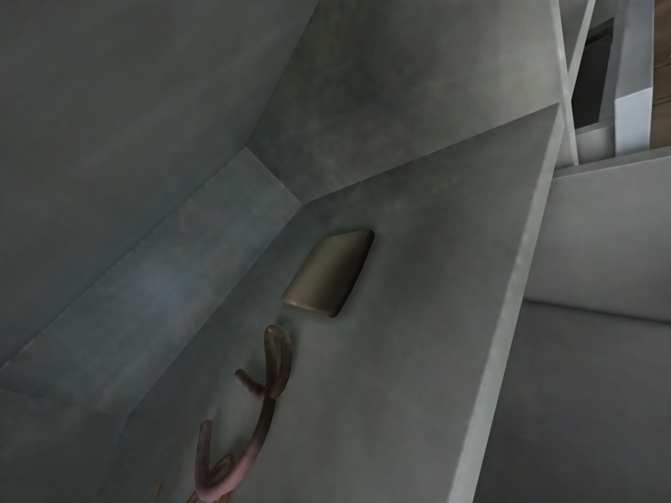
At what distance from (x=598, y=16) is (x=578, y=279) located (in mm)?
545

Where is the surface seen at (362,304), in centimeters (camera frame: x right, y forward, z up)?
(2.0, 15.3, -3.9)

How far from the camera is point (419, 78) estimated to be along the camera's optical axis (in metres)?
0.186

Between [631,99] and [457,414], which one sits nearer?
[457,414]

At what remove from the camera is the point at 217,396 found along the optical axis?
202mm

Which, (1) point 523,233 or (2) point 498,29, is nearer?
(1) point 523,233

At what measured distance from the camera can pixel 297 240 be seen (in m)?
0.357

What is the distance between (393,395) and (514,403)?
0.275 meters

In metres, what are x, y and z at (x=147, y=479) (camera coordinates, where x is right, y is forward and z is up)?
(-0.173, 0.189, -0.211)

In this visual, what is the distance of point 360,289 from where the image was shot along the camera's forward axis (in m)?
0.164

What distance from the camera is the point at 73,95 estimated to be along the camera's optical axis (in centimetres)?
7.8

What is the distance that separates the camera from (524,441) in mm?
230

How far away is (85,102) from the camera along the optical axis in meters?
0.084

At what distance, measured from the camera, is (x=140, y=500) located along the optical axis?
6.95 inches

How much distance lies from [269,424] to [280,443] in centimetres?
1.4

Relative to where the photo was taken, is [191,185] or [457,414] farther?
[191,185]

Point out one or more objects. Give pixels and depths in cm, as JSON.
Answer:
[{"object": "dark wallet", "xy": [324, 275], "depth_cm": 19.7}]

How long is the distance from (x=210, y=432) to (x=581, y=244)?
1.255 ft
